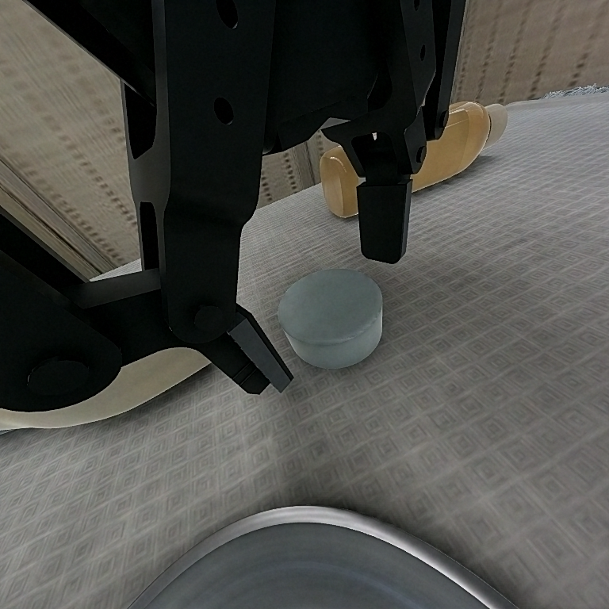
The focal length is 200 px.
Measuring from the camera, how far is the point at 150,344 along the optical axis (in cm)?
3.7

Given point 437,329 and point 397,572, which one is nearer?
point 397,572

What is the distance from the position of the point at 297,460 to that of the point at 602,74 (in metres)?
0.722

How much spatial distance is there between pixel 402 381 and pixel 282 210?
0.266 m

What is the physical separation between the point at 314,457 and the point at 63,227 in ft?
1.644

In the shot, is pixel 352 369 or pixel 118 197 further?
pixel 118 197

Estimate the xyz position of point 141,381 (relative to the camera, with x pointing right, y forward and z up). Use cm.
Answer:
(-7.3, 8.9, -3.5)

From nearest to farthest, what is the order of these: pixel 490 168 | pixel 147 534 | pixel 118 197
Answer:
pixel 147 534
pixel 490 168
pixel 118 197

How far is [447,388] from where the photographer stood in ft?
0.253

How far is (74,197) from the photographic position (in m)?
0.312

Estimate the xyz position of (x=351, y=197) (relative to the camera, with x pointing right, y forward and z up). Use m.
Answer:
(0.043, 0.180, 0.098)

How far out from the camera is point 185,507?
0.237 feet

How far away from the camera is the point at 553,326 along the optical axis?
8.3 cm

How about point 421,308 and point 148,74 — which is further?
point 421,308

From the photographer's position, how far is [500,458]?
0.199 ft

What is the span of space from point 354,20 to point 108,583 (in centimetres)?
16.4

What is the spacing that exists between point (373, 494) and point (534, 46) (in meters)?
0.785

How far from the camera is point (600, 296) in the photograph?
3.42 inches

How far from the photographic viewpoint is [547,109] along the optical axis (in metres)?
0.291

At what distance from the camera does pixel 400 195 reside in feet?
0.262

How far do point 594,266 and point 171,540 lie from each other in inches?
8.43

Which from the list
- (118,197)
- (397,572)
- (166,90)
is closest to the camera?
(166,90)

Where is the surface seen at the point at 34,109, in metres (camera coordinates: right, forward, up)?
(-0.350, 0.257, 0.252)
